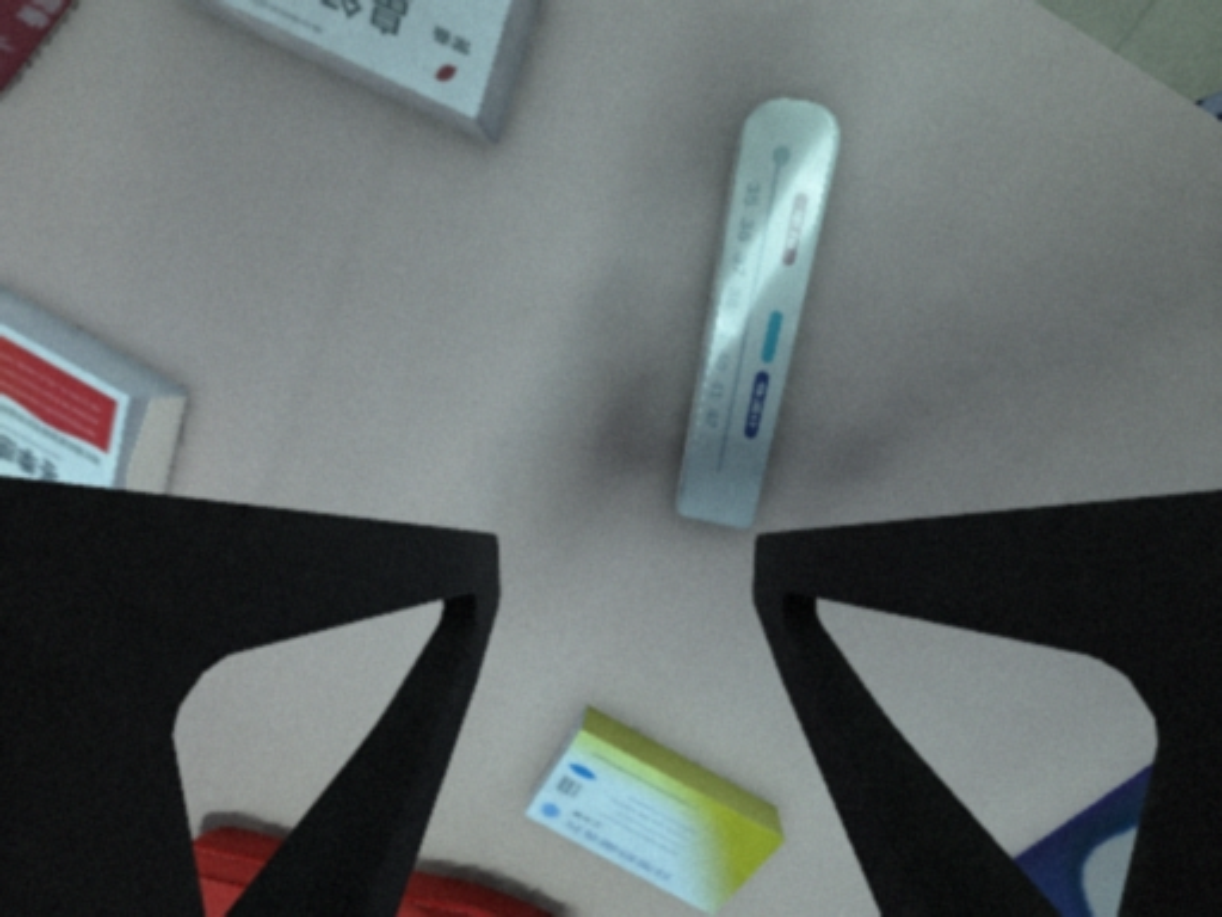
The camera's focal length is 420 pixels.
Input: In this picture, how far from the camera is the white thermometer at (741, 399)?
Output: Somewhere near 149 millimetres.
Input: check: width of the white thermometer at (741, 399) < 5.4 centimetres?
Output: Yes
